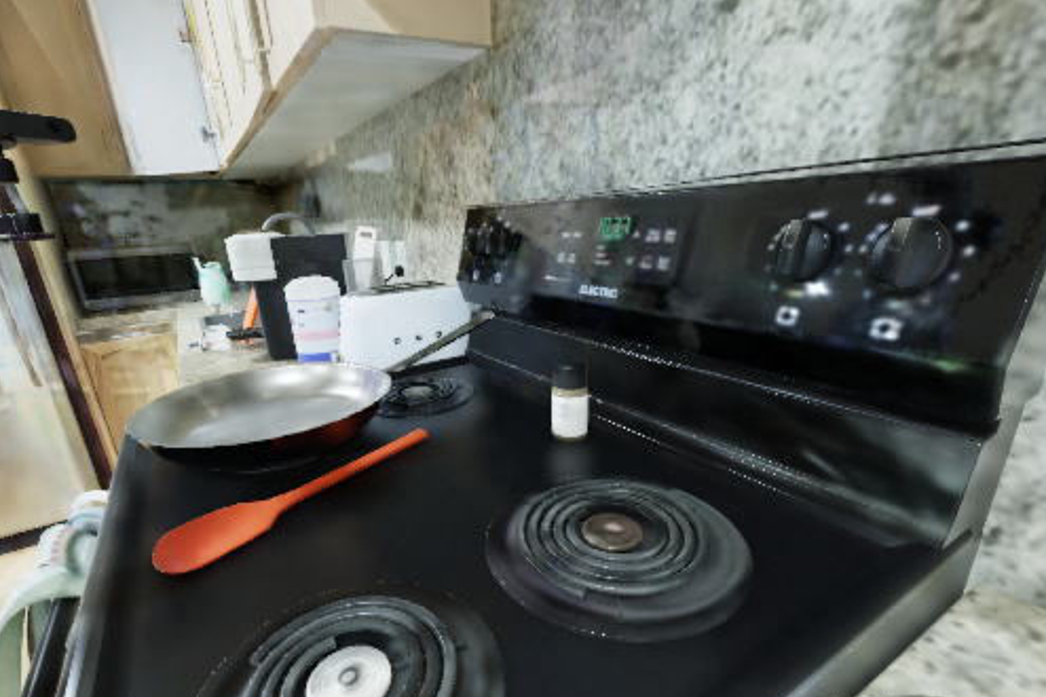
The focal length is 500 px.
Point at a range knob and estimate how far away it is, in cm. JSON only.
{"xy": [894, 262], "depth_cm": 33.6}
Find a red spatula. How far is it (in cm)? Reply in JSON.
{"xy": [225, 535], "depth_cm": 44.5}
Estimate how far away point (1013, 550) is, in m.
0.408
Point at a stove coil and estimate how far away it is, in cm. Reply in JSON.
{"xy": [590, 564], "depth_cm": 37.7}
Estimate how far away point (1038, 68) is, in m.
0.339
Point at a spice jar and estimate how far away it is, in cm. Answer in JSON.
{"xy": [567, 374], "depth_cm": 57.5}
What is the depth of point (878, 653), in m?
0.355
